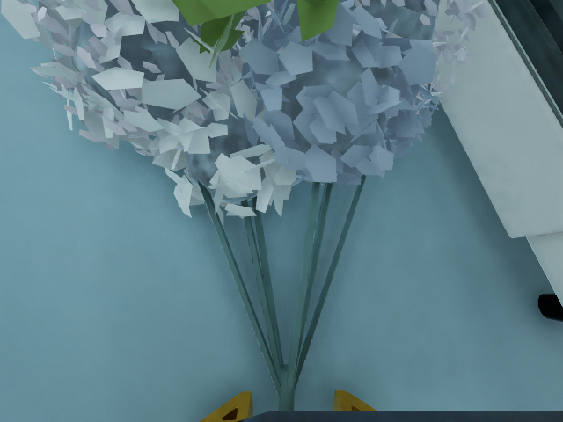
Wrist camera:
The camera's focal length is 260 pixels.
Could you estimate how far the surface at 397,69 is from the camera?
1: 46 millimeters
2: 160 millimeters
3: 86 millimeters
3: 86 millimeters
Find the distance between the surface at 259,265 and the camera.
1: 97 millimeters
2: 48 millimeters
1: 97 millimeters
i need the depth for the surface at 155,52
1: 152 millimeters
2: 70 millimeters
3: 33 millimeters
2: 70 millimeters
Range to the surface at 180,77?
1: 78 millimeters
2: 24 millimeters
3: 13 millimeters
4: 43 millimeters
1: 78 millimeters
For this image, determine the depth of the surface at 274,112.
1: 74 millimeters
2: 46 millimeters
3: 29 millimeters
1: 74 millimeters
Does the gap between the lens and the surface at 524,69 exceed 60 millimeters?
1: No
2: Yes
2: Yes
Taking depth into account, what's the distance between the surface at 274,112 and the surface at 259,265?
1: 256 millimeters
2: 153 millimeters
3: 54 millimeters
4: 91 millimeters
3: 54 millimeters
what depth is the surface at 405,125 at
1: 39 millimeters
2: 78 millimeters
2: 78 millimeters
